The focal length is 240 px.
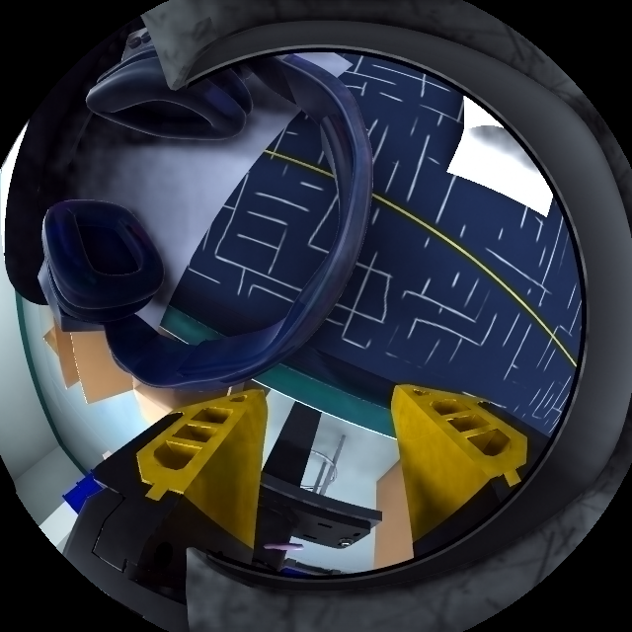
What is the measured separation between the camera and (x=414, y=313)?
12.6 cm

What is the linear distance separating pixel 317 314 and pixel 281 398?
1.050 metres

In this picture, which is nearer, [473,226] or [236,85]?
[236,85]

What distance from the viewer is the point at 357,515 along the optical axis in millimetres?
165

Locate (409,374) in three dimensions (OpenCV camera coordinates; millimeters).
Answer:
(57, 36, 135)

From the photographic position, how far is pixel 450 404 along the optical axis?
0.070 m

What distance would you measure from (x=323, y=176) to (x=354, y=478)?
1.423 meters

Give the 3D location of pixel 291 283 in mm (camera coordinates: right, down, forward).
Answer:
(-14, -18, 134)

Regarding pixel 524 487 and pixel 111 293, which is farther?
pixel 111 293

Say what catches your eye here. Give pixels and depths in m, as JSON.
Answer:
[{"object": "dark blue headphones", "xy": [118, 265], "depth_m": 0.116}]

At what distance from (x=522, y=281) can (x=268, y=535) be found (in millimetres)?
256

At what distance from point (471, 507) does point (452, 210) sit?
0.428 ft

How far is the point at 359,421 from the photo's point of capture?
0.153 m

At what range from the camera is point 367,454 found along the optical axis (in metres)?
1.058

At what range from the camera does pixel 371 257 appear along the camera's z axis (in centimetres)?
12.3

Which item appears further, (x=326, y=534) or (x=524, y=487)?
(x=326, y=534)

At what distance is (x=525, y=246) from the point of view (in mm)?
102

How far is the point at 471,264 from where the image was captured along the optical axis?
113 millimetres
